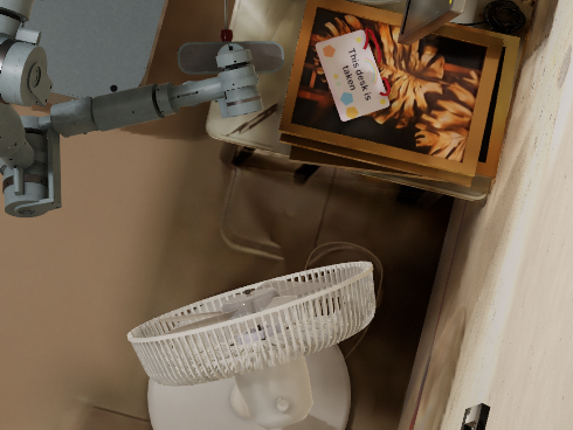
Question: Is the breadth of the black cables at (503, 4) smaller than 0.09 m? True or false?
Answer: True

